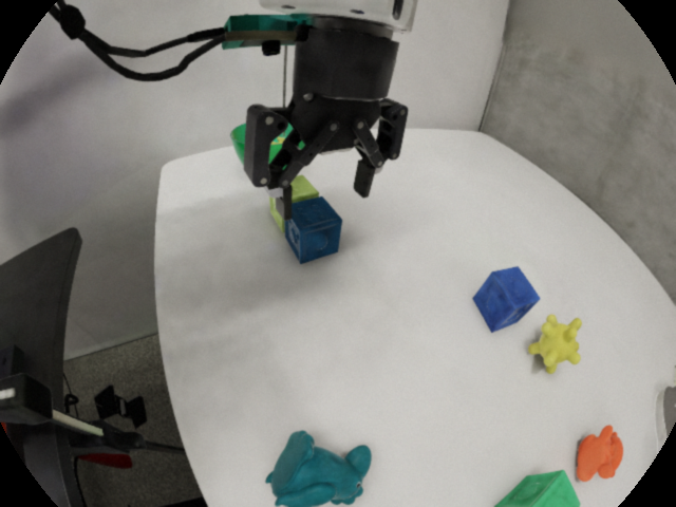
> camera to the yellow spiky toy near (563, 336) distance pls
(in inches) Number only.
8.0
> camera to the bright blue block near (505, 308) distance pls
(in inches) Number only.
9.7
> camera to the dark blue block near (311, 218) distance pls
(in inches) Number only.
11.8
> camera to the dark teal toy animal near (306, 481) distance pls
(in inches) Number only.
4.7
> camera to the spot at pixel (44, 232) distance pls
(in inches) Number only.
14.6
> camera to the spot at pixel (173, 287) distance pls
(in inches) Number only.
10.6
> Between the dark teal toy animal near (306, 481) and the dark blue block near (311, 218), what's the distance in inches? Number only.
10.2
